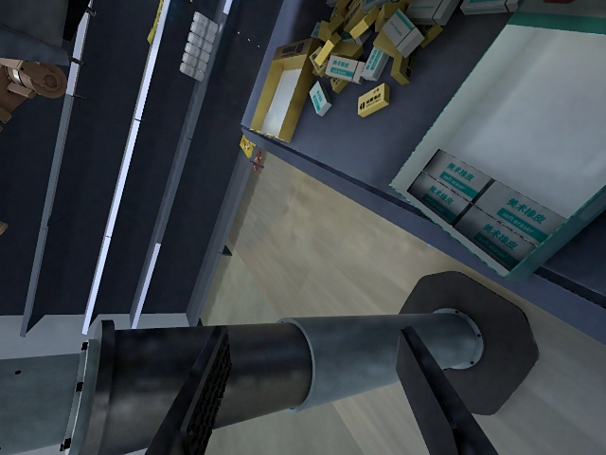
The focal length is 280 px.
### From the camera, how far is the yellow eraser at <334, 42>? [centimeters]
approximately 35.2 cm

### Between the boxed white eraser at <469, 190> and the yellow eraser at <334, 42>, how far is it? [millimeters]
approximately 264 mm

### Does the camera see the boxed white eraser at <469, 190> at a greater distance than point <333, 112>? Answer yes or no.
no

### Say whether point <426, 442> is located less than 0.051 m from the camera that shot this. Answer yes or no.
no

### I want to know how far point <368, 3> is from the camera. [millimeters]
approximately 311 mm

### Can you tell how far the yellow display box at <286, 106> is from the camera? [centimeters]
approximately 48.9 cm

